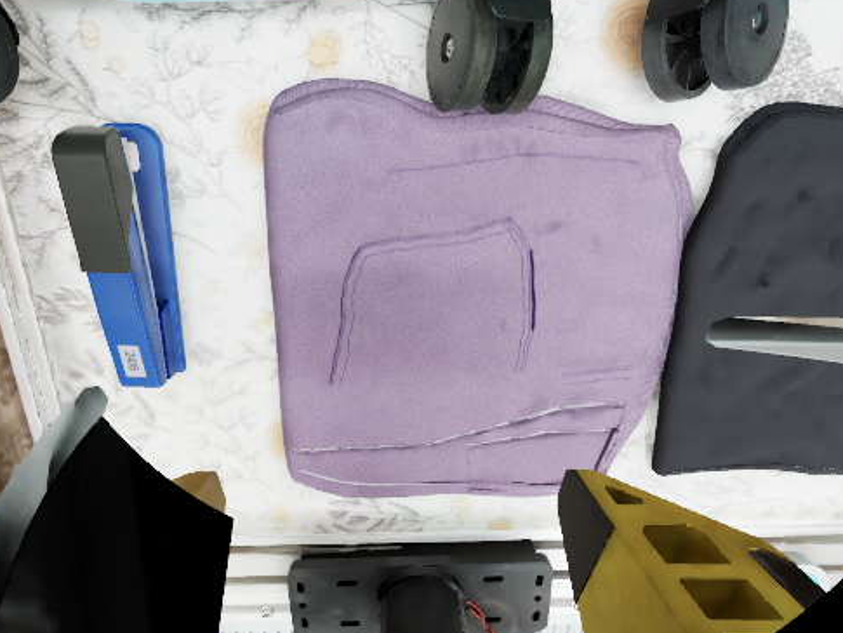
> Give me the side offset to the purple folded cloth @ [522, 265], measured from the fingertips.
0.08m right or so.
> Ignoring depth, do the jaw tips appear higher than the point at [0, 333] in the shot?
No.
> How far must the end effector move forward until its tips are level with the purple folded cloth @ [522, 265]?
Around 0.21m to go.
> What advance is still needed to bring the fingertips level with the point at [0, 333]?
It's 0.24m.
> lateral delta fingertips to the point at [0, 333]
That's 0.30m left.
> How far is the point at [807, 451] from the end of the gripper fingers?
0.37m.
